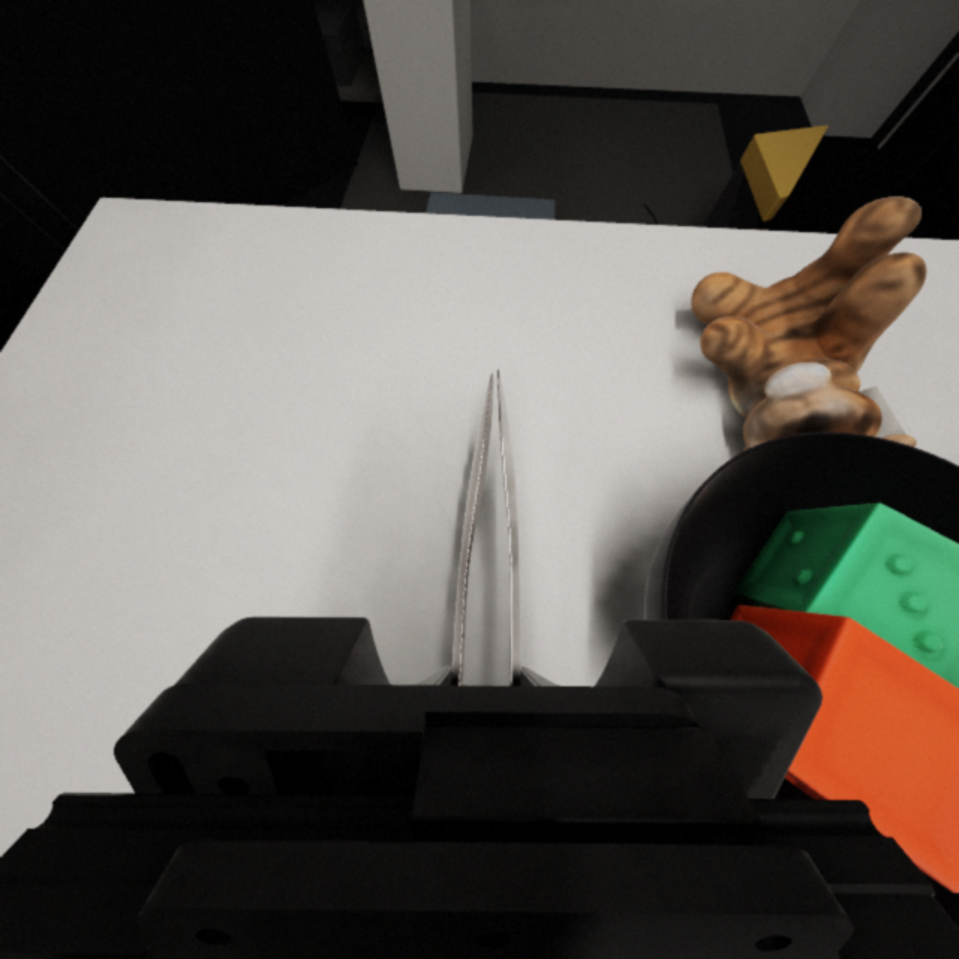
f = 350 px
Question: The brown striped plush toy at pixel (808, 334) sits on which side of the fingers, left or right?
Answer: Pretty sure it's right.

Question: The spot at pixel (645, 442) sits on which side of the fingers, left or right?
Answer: Pretty sure it's right.

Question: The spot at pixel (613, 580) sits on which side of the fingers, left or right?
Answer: Pretty sure it's right.

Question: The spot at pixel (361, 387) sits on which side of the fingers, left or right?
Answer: Pretty sure it's left.

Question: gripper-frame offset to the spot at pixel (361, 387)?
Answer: It's 84 mm to the left, 100 mm up and 144 mm forward in the gripper's frame.

